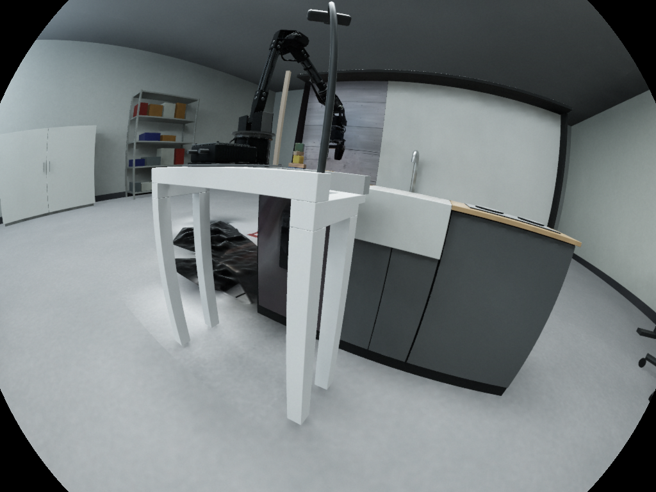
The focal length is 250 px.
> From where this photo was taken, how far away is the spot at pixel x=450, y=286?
23.4 in
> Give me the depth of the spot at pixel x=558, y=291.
17.6 in
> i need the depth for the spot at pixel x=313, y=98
34.1 in
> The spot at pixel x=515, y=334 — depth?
20.7 in
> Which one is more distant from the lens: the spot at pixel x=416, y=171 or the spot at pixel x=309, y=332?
the spot at pixel x=416, y=171
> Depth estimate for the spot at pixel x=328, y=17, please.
14.2 in
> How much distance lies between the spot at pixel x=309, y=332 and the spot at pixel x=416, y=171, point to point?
24.0 in
